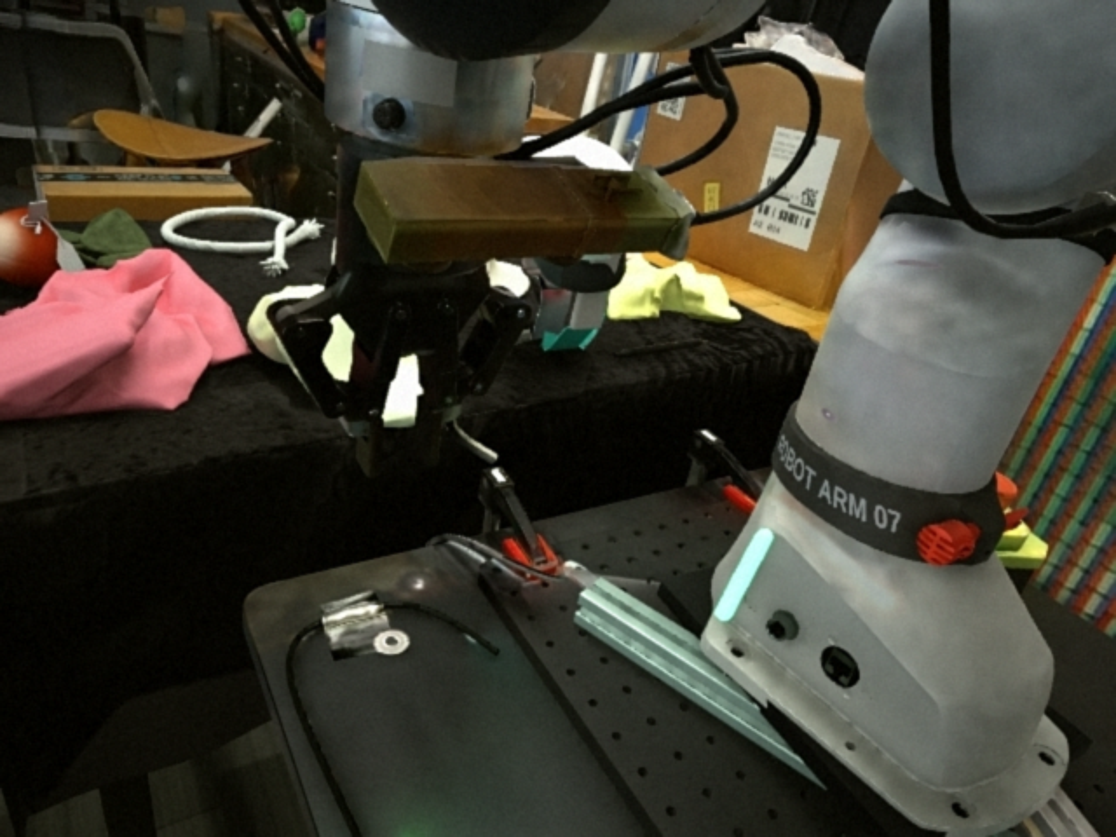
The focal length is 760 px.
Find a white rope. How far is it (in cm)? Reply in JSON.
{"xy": [182, 218], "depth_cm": 99.4}
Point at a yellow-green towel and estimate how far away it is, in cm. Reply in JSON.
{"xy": [696, 290], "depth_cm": 96.9}
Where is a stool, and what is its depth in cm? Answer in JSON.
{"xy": [201, 150], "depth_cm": 184.5}
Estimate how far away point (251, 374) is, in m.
0.684
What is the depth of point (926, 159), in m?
0.285
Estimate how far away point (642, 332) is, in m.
0.931
